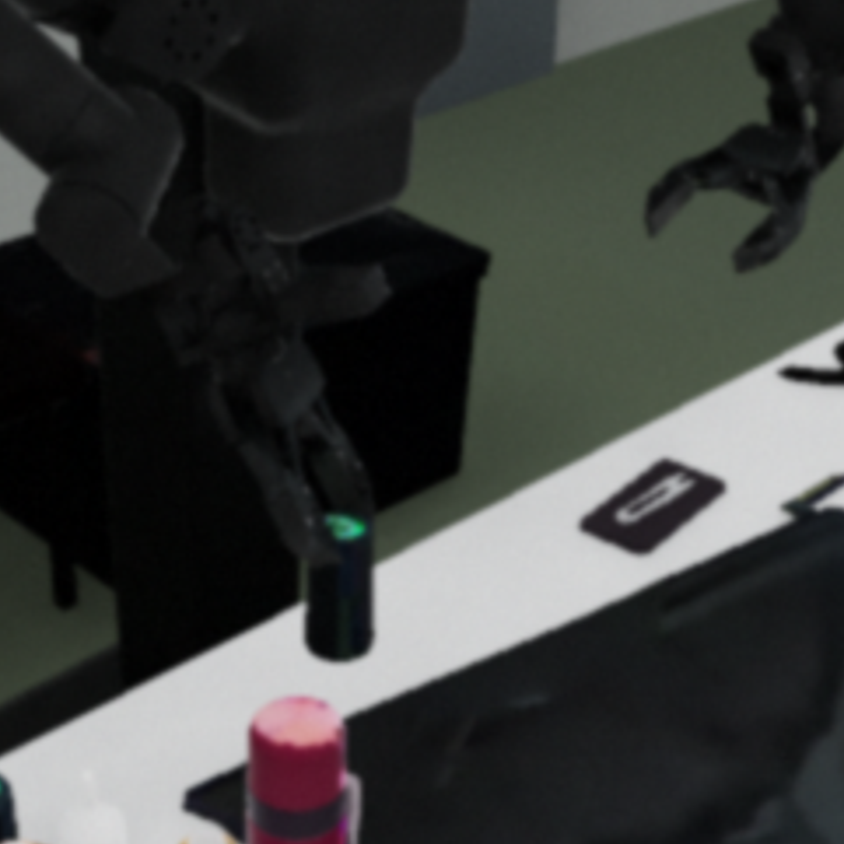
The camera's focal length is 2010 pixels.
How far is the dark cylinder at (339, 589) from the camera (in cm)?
157.9
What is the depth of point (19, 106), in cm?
135.0
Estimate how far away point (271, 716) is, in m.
1.314
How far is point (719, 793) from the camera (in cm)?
161.3
